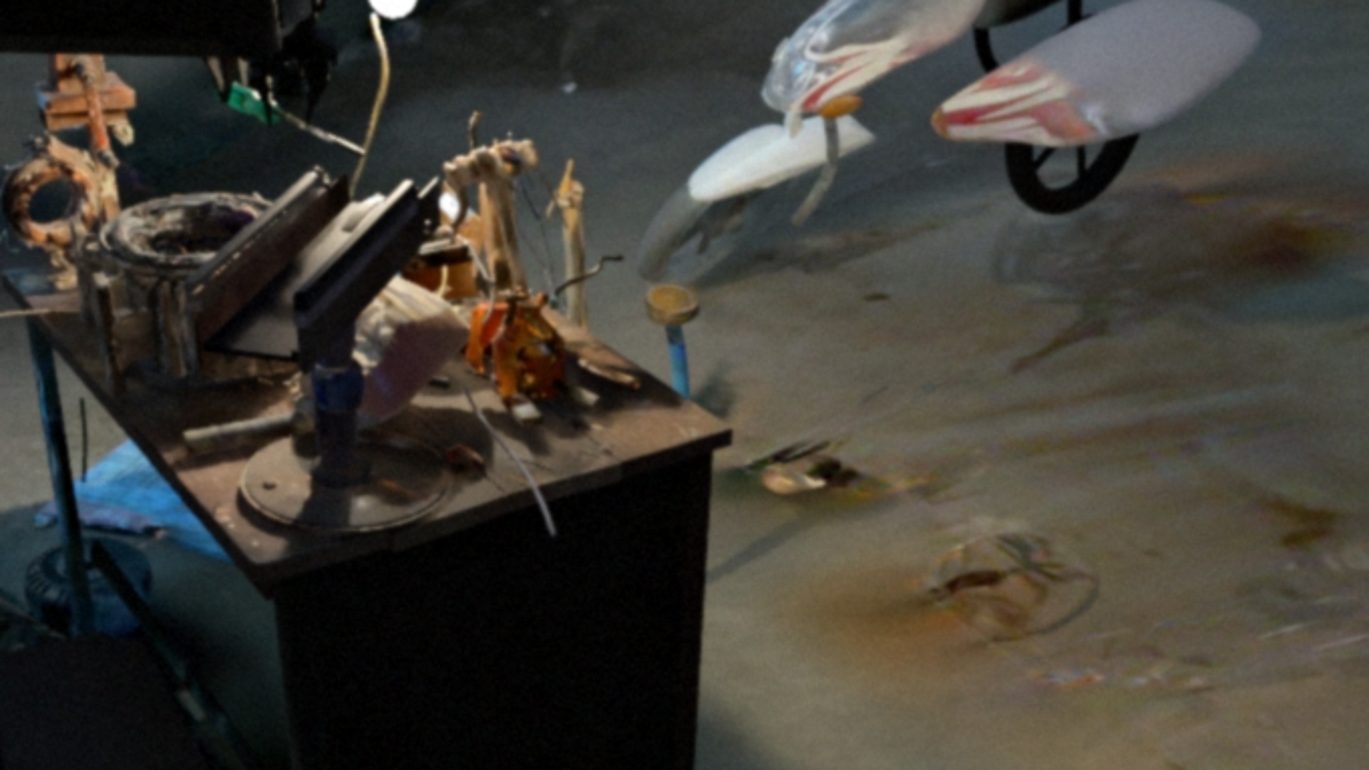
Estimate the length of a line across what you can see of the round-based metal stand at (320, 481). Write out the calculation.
Physical span ≈ 24.6 cm
Edges: (239, 481), (454, 481)
Span in pixels = 454 - 239 = 215 px
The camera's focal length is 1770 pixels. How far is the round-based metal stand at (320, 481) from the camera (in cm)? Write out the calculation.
Depth = focal length · physical span / span in pixels = 1770 · 24.6 / 215 = 202.5 cm
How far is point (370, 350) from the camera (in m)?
2.095
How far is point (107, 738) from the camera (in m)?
2.523
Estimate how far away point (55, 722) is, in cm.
255.3
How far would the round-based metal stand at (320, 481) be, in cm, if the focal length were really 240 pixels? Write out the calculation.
Depth = focal length · physical span / span in pixels = 240 · 24.6 / 215 = 27.5 cm
